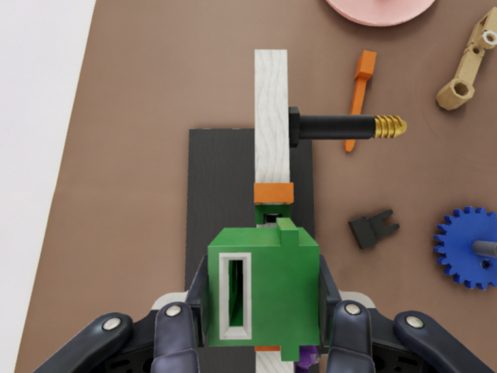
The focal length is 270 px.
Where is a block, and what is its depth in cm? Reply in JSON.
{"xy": [248, 269], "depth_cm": 11.8}
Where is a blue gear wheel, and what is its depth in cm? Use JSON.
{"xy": [460, 233], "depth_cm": 35.2}
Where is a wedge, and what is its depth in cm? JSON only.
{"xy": [363, 65], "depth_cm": 38.0}
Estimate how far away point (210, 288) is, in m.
0.117
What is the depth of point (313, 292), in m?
0.118
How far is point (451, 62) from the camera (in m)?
0.410
